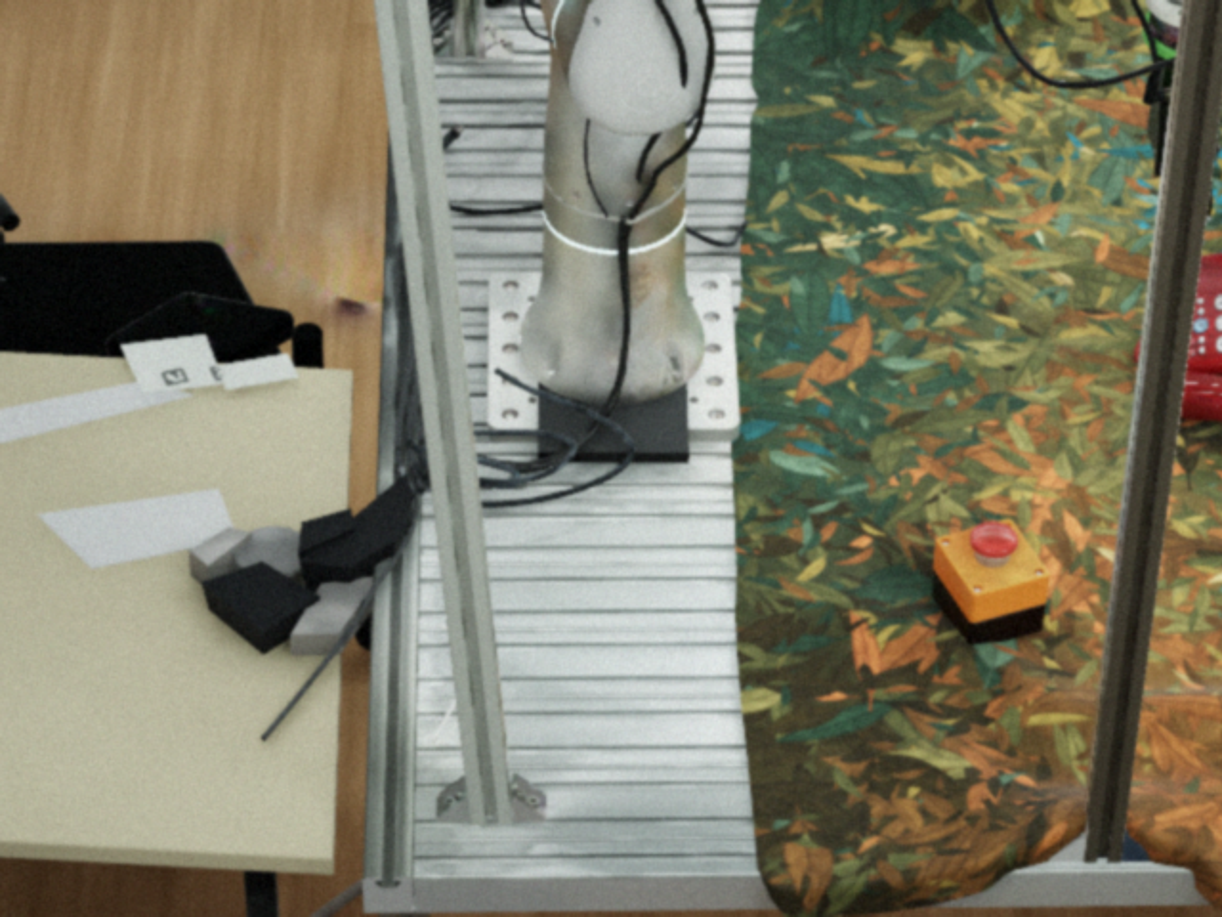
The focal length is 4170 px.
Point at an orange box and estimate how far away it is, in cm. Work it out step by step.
Location: (969, 568)
Edges: (974, 527), (1006, 639)
Apparent size = √((1006 - 974)² + (639 - 527)²) = 116 px
Real size ≈ 10.0 cm
Depth = focal length × real size / apparent size = 4170 × 10.0 / 116 = 359.5 cm
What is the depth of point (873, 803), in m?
3.301
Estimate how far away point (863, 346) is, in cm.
373.4
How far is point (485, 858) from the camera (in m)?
3.255
